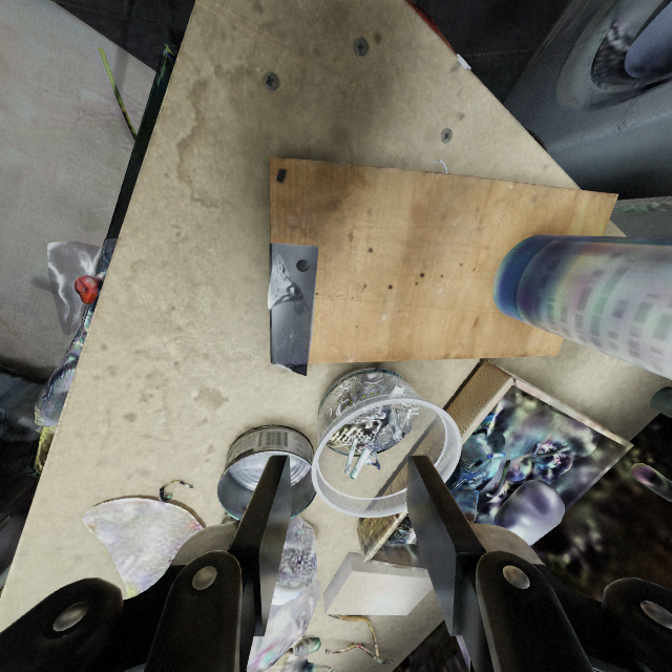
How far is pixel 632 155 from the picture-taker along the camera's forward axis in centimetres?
56.8

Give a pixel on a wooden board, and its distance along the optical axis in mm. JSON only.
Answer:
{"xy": [436, 248], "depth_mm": 194}

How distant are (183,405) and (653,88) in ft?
3.080

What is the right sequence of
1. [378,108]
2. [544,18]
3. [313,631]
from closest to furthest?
[378,108] < [313,631] < [544,18]

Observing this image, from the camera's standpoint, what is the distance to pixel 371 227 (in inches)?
7.12

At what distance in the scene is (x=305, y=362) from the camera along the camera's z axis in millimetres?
213

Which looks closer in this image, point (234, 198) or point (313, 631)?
point (234, 198)

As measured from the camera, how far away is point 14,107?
0.786 metres

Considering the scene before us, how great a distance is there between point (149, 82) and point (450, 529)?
1256mm

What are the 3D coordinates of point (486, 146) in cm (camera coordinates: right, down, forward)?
(10.9, -13.7, 19.4)

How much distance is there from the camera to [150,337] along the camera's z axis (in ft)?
0.672

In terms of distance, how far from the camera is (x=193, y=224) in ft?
0.596

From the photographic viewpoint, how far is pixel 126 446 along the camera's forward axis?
9.29 inches

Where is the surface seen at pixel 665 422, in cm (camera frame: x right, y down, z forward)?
(41.7, 11.0, 34.1)

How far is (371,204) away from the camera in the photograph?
0.574ft

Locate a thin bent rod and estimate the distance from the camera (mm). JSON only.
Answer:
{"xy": [351, 617], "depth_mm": 396}

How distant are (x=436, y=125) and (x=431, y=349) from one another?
162 mm

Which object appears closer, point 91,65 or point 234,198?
point 234,198

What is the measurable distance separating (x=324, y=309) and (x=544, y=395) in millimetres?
212
